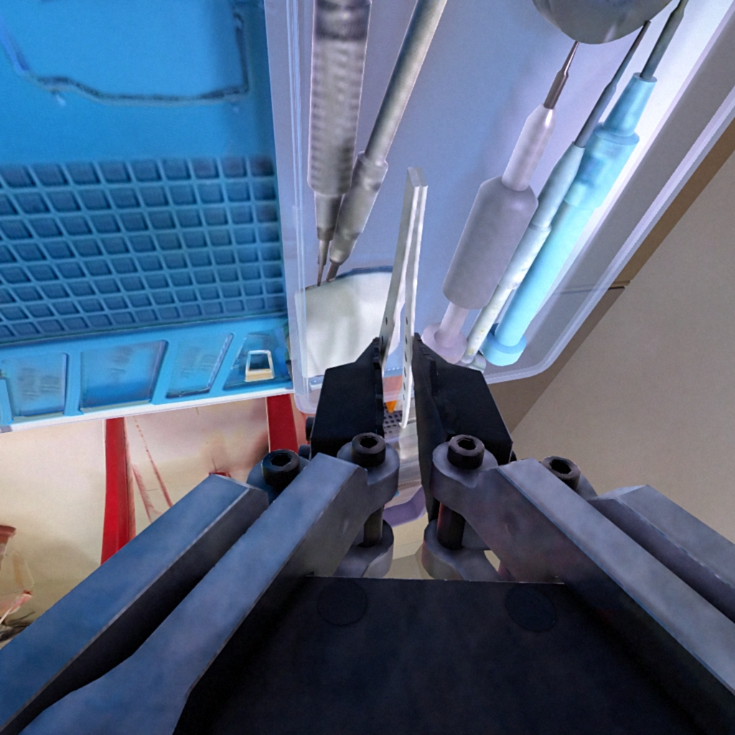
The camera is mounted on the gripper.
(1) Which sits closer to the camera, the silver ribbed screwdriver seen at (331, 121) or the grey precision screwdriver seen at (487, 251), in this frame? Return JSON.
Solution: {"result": "silver ribbed screwdriver"}
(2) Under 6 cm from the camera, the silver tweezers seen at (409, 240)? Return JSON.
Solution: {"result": false}
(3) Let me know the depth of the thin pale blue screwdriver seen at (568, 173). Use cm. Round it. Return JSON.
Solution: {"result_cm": 12}
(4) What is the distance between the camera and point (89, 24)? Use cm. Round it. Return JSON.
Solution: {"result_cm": 10}
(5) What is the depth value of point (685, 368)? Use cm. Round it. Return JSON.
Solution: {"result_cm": 82}
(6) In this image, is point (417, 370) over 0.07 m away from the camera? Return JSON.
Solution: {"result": true}
